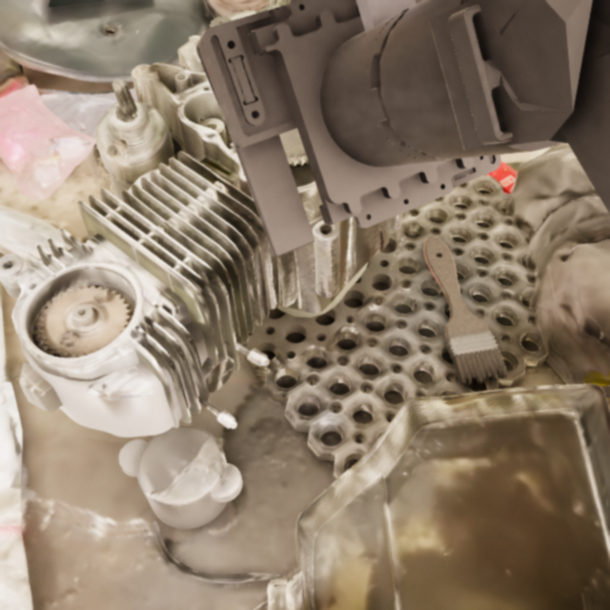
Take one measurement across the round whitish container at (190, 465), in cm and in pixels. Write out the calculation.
True size ≈ 7.6 cm
Opposite edges: (146, 498), (220, 443)
Apparent size = √((220 - 146)² + (498 - 443)²) = 92 px
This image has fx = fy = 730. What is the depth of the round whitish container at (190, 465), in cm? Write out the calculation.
Depth = focal length · true size / apparent size = 730 · 7.6 / 92 = 60.3 cm
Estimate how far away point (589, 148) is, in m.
0.16
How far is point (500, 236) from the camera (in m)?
0.83
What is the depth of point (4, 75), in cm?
96.4
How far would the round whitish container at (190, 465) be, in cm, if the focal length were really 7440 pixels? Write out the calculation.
Depth = focal length · true size / apparent size = 7440 · 7.6 / 92 = 614.6 cm
